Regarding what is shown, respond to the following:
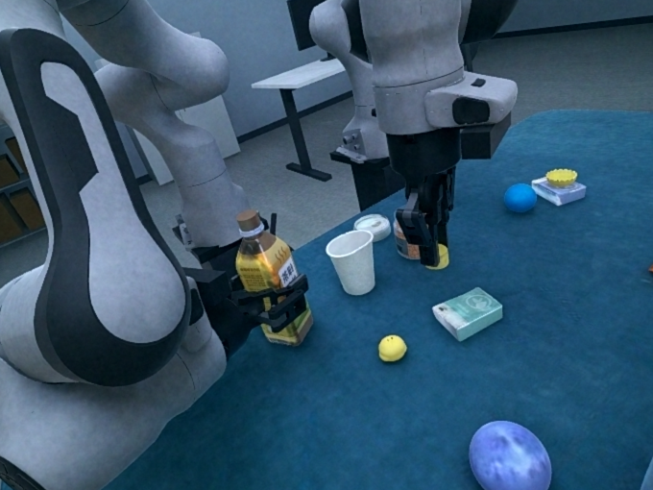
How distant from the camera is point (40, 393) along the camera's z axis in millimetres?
283

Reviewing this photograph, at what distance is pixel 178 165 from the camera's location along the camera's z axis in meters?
0.76

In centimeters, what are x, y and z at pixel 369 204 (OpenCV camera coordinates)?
(12.4, -12.0, 116.0)

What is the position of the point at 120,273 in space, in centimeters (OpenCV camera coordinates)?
(-12.8, 1.7, 24.0)

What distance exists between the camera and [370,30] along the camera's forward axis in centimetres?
35.5

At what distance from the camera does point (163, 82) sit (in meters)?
0.67

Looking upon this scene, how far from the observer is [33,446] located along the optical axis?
0.26m

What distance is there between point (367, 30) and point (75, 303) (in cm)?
32.2

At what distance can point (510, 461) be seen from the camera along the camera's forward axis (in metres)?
0.32

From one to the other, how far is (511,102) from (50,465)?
1.492 feet

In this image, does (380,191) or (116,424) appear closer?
(116,424)

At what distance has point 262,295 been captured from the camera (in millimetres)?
467

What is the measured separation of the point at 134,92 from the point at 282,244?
16.75 inches

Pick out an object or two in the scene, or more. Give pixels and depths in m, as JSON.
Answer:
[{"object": "purple ball", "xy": [504, 444], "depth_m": 0.331}, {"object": "blue ball", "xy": [521, 199], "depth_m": 0.689}, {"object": "yellow toy duck", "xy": [391, 346], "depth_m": 0.489}]

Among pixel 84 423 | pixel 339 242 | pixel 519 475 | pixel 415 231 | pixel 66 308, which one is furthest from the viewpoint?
pixel 339 242

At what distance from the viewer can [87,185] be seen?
0.824 feet

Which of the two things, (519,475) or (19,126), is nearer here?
(19,126)

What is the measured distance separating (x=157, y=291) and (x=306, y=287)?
0.27 m
